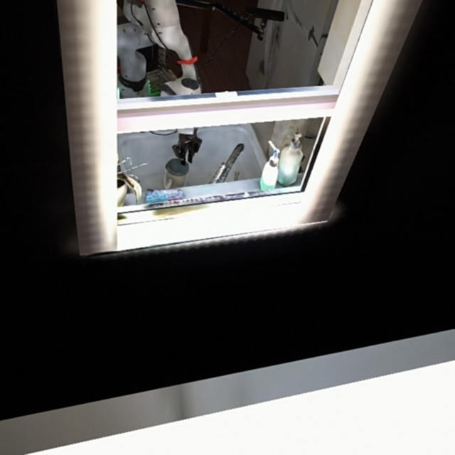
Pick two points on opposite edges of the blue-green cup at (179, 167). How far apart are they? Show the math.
Physical size ~ 8.9 cm
Opposite edges: (167, 167), (188, 167)
Size in the image = 188 - 167 = 21 px
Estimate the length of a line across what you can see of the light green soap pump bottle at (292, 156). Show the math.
Physical size ~ 7.2 cm
Opposite edges: (280, 153), (302, 159)
Size in the image = sqrt((302 - 280)**2 + (159 - 153)**2) = 23 px
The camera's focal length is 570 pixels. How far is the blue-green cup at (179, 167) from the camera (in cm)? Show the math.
Distance from the camera = focal length * physical size / size in the image = 570 * 8.9 / 21 = 241.6 cm
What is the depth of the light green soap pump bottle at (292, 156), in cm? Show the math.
Distance from the camera = focal length * physical size / size in the image = 570 * 7.2 / 23 = 178.4 cm
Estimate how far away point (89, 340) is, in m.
2.114
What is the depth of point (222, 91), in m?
4.094
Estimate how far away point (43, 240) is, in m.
1.611
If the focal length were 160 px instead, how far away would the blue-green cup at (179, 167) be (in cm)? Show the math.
Distance from the camera = focal length * physical size / size in the image = 160 * 8.9 / 21 = 67.8 cm
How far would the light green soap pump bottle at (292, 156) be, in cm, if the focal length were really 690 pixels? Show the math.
Distance from the camera = focal length * physical size / size in the image = 690 * 7.2 / 23 = 216.0 cm
